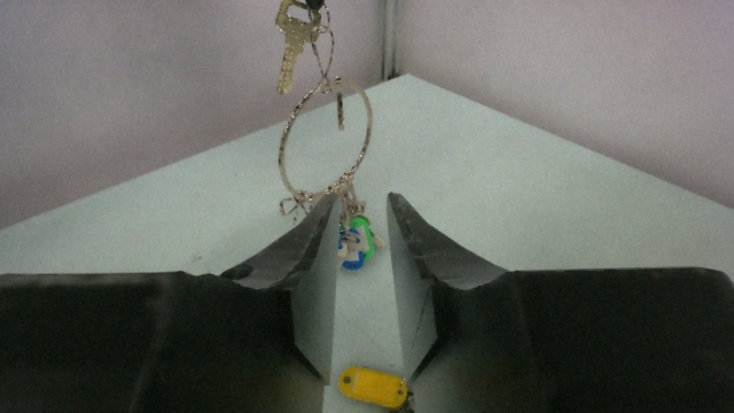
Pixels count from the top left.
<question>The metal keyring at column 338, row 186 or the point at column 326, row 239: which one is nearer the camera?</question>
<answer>The point at column 326, row 239.</answer>
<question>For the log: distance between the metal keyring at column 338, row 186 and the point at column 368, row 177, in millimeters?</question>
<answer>171mm.</answer>
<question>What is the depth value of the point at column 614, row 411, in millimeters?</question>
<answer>27mm.</answer>
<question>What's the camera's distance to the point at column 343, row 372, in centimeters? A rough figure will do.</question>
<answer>27cm.</answer>
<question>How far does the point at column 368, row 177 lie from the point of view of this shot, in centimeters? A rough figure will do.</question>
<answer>44cm.</answer>
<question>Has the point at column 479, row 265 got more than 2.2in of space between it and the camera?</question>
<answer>Yes.</answer>
